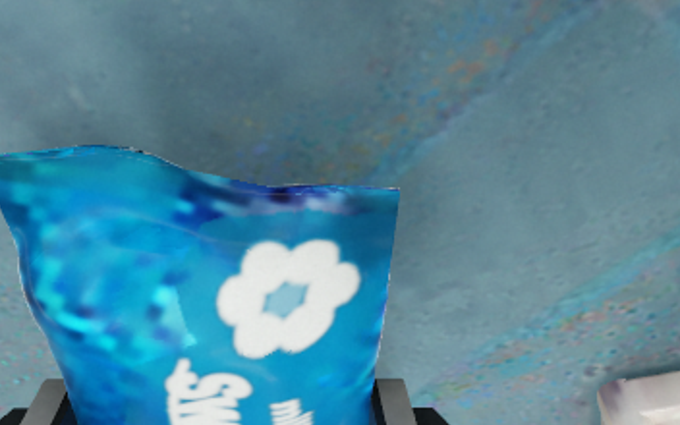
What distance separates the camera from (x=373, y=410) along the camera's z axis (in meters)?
0.122

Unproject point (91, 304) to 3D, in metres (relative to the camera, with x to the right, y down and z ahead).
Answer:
(-0.037, 0.013, 0.101)

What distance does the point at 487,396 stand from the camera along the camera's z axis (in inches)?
8.27

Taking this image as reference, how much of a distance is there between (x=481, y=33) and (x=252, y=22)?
4.4 centimetres

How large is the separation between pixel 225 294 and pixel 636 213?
0.347 feet

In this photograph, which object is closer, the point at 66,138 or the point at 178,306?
the point at 178,306

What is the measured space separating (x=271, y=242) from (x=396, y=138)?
0.178 ft

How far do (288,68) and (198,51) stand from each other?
0.018 metres

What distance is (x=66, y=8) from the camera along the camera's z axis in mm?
123

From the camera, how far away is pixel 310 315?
107mm

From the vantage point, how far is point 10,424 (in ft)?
0.392

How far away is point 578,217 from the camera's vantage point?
16.6 cm

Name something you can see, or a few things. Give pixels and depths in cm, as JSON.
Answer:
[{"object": "blue snack packet", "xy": [217, 354], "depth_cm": 10.5}]

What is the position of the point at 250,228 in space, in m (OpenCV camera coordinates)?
(-0.013, 0.002, 0.101)

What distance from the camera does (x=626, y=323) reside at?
192mm

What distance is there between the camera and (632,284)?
18.2 cm
